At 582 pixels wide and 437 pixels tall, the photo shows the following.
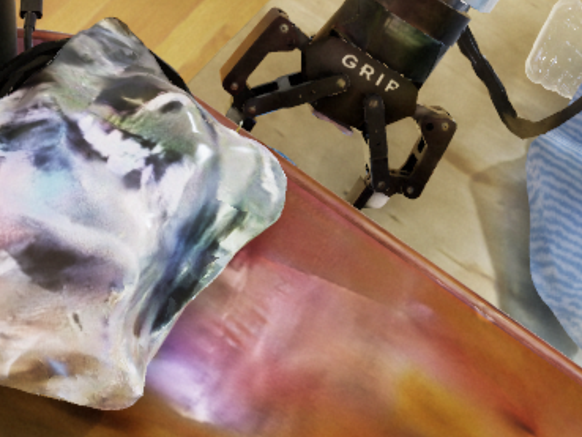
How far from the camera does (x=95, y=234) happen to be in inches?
25.24

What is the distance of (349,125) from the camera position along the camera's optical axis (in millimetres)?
854

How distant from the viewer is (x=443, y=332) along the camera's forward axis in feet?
2.335

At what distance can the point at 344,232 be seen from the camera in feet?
2.412

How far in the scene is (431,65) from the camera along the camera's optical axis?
835 millimetres

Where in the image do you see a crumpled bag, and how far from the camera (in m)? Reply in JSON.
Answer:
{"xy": [27, 224], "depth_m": 0.642}

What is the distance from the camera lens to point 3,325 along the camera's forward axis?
0.643 metres

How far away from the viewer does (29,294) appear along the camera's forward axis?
640 millimetres

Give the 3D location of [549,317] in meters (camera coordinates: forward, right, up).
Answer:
(0.889, 0.168, -0.065)

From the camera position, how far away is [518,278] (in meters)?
0.901

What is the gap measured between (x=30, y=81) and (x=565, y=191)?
37.3cm

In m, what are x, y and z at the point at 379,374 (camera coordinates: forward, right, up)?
(0.698, 0.045, -0.081)
